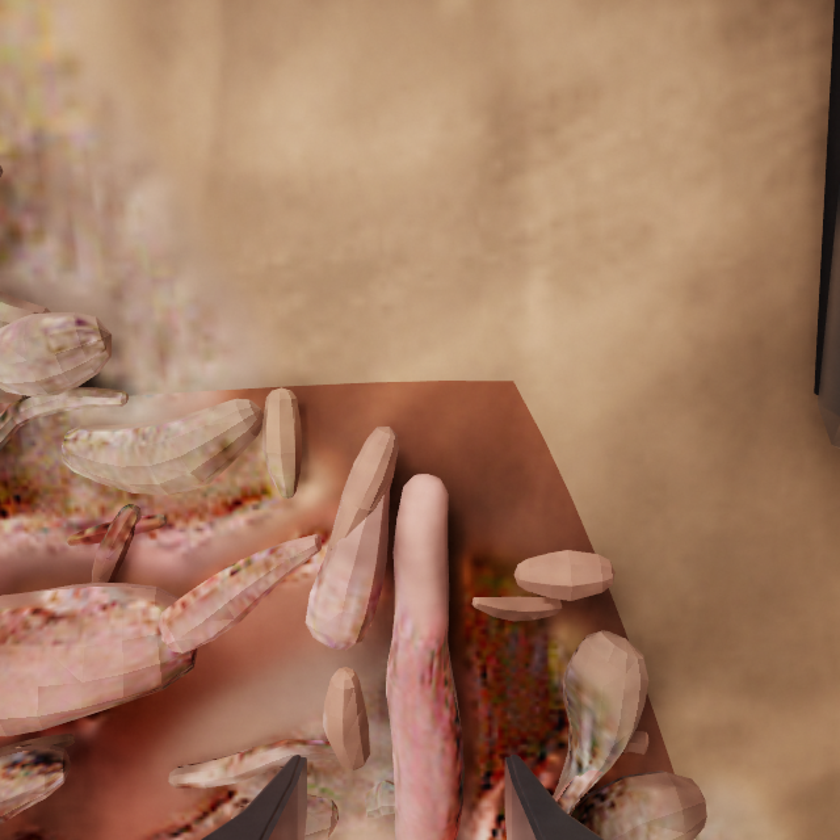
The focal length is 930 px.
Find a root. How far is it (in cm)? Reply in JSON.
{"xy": [429, 672], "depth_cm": 18.3}
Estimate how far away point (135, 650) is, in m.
0.170
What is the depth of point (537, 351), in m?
0.181
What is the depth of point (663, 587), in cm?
19.2
